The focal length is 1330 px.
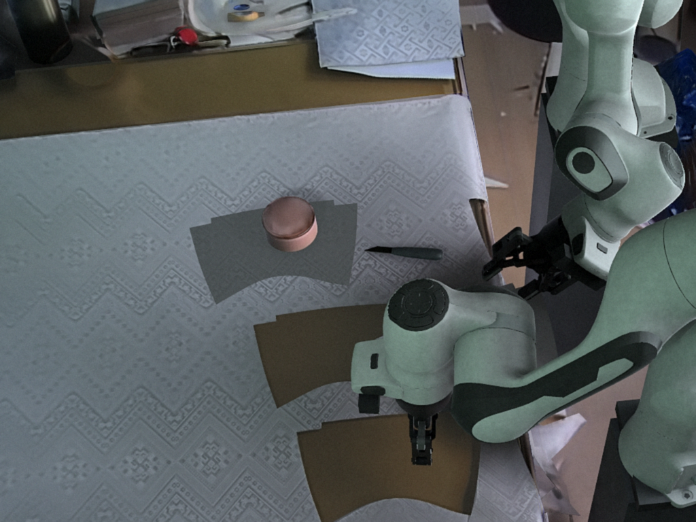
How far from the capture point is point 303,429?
205.7cm

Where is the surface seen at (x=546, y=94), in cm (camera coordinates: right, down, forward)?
(36.0, -30.2, 240.2)

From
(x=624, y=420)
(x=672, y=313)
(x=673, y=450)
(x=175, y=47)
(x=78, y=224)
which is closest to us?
(x=672, y=313)

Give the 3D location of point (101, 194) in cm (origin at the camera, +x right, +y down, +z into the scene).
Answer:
(-43.4, -11.7, 233.6)

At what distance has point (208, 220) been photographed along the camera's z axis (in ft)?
7.514

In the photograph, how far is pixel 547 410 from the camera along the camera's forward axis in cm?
148.1

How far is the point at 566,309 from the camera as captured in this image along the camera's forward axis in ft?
9.093

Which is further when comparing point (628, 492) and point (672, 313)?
point (628, 492)

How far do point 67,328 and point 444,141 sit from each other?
28.79 inches

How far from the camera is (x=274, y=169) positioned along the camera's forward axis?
2343 mm

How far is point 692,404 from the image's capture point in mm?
1616

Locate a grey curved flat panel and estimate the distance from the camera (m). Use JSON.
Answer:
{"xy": [228, 244], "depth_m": 2.255}

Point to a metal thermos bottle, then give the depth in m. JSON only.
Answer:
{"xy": [49, 23], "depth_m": 2.456}

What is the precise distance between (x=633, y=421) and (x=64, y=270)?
3.198 ft

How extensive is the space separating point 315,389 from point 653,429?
1.763 feet

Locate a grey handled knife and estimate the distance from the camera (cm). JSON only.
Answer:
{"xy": [412, 250], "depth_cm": 220.9}

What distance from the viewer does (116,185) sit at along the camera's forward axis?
2.345 m

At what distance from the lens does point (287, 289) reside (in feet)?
7.224

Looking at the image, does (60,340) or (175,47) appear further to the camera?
(175,47)

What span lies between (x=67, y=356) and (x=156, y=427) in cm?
20.5
